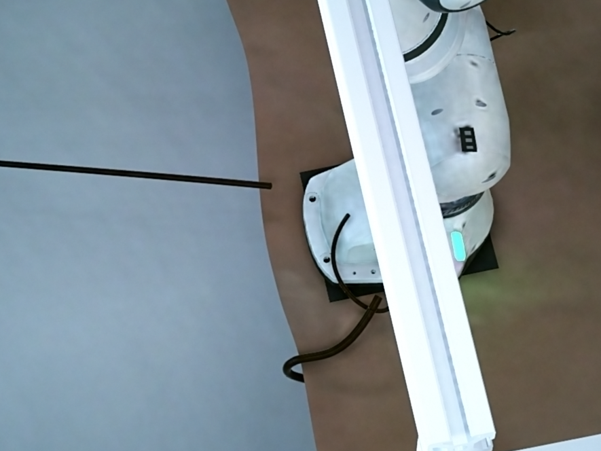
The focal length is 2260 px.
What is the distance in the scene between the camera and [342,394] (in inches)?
102.51

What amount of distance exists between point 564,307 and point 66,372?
1.009m

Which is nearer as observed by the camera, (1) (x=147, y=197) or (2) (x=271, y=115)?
(2) (x=271, y=115)

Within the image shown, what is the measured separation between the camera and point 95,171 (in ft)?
9.120

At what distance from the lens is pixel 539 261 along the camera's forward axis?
8.745 ft

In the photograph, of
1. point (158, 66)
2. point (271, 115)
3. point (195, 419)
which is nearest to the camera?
point (271, 115)

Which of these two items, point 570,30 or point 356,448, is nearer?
point 356,448

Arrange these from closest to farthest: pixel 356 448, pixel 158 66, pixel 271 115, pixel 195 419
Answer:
pixel 356 448
pixel 271 115
pixel 195 419
pixel 158 66

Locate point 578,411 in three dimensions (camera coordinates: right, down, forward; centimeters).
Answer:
(31.9, 21.3, 259.1)

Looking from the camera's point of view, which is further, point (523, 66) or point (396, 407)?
point (523, 66)

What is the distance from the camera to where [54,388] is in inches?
133.25

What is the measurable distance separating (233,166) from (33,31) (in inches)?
15.92

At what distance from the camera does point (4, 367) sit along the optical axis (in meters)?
3.399

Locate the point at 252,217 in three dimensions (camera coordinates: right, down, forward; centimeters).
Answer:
(-7.3, -1.3, 349.0)

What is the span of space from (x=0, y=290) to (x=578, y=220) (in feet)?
3.617

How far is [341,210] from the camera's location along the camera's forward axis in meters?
2.606

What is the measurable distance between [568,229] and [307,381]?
362 mm

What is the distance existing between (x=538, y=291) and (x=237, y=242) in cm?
90.7

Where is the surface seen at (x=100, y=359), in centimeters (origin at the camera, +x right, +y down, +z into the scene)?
(-30.1, 20.2, 340.2)

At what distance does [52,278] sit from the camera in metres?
3.455

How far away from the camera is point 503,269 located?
2662mm

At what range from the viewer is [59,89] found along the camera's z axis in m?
3.583

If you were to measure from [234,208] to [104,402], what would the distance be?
0.369 m
